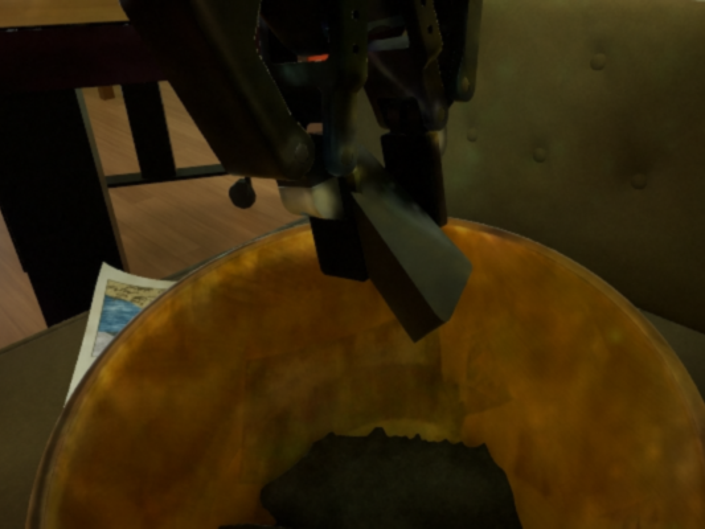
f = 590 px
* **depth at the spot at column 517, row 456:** 34.1 centimeters.
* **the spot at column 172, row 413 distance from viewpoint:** 33.2 centimeters.
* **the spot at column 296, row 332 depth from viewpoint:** 37.9 centimeters.
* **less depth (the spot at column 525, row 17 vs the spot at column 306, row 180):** The spot at column 306, row 180.
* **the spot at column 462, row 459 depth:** 35.0 centimeters.
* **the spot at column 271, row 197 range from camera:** 197.0 centimeters.
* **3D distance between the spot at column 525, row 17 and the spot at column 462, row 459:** 49.0 centimeters.
